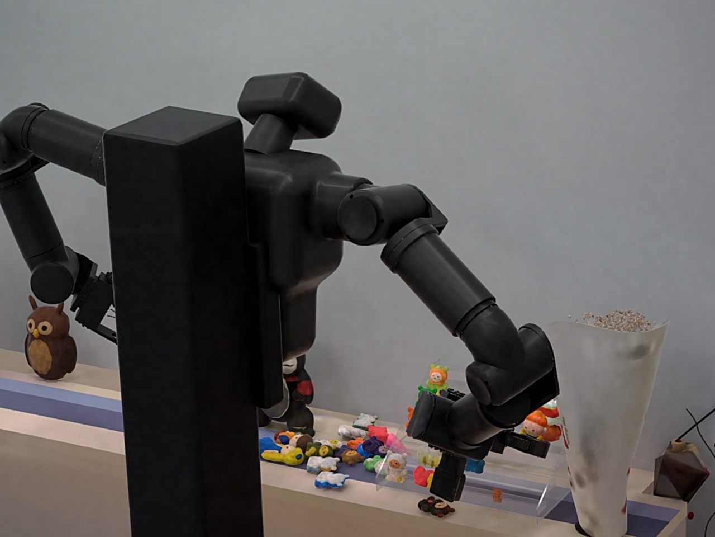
What's the depth of the white bear at pixel [396, 469] in this frame, in meters? Answer in JSON.
Answer: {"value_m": 4.11}
I want to know how far the dried flower bouquet at pixel [606, 372] is from the camera. Give it in meters. Answer in JSON.
Answer: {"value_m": 3.74}
Camera distance of the yellow haired figurine at pixel [279, 450], in meters? Answer in JSON.
Answer: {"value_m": 4.25}
Is the camera more than 9 metres away from the surface at [295, 208]? Answer in JSON.
Answer: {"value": false}
Checking: how far is the dark brown statue at pixel [49, 335] from my camera right now, in meters? Answer in JSON.
Answer: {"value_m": 4.58}
